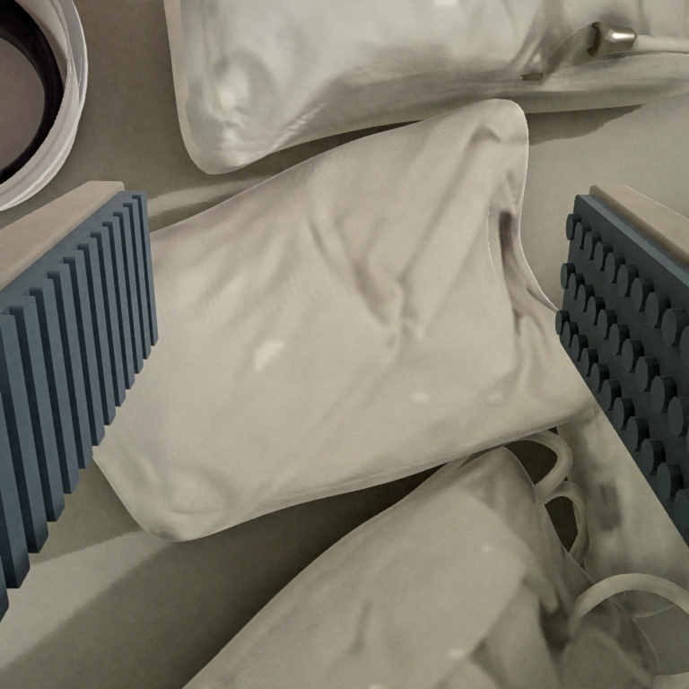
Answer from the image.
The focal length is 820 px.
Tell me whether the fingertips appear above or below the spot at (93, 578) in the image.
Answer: Above
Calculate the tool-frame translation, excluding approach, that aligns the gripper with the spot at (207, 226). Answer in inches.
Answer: 1.6 inches left, then 1.1 inches down
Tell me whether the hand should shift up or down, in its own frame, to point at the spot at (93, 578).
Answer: Down
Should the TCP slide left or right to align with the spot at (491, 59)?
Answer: Right
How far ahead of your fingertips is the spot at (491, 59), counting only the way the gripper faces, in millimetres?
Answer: 140 millimetres
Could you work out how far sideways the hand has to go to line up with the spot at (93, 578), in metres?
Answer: 0.086 metres left
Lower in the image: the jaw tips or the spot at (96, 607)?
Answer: The spot at (96, 607)
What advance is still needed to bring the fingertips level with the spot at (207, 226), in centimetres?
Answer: 12.4 centimetres
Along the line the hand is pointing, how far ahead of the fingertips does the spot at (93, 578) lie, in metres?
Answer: 0.123 metres
